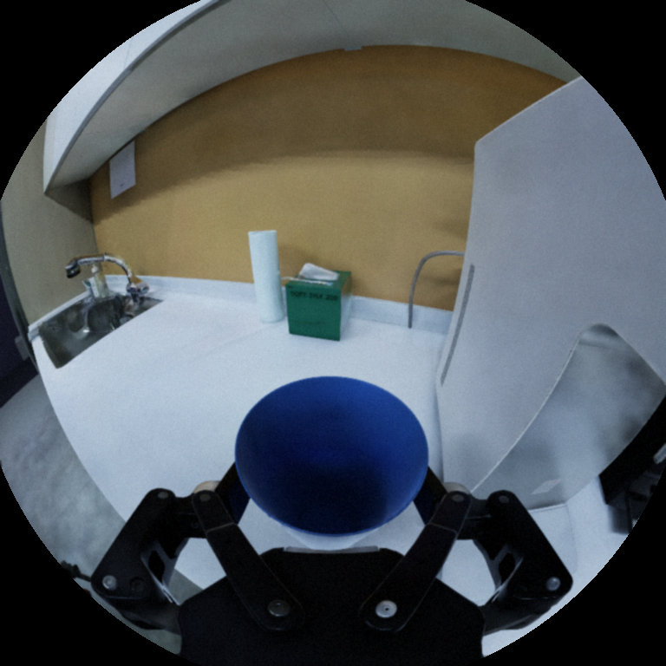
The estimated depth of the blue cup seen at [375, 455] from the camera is 0.149 meters.
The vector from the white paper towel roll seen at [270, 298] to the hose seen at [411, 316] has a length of 0.323 meters.
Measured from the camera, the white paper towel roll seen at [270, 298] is 0.547 meters away.
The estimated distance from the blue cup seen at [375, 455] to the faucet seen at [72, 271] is 1.009 meters.
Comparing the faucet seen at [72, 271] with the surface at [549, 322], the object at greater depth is the faucet seen at [72, 271].
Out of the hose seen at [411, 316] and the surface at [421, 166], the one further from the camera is the hose seen at [411, 316].
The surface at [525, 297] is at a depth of 0.133 meters.
